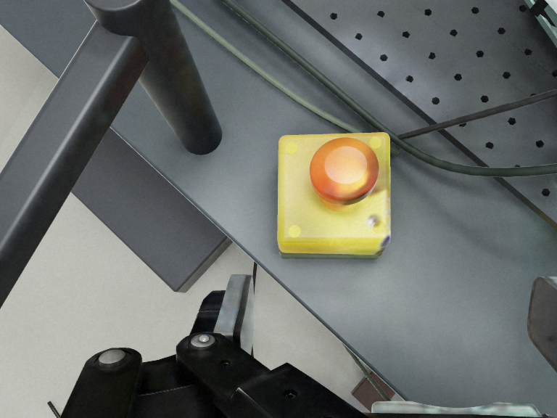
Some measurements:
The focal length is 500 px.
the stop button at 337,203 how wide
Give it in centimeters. Close to 7.0 centimeters.
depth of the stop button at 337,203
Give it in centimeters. Its depth is about 28.4 centimeters.
